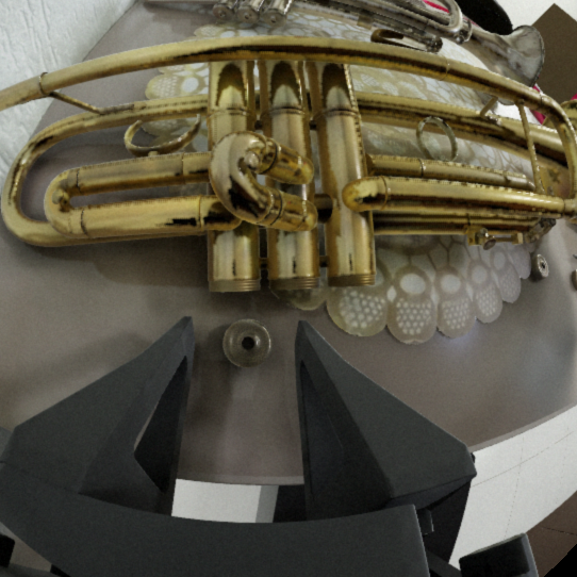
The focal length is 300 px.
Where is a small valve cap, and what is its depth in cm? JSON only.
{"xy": [241, 332], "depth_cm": 12.3}
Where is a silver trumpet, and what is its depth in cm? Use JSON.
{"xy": [410, 20], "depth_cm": 18.8}
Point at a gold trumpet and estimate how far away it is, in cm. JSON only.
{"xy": [389, 182], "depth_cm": 10.0}
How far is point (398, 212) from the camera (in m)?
0.12
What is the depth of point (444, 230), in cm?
12.1
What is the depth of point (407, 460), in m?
0.04
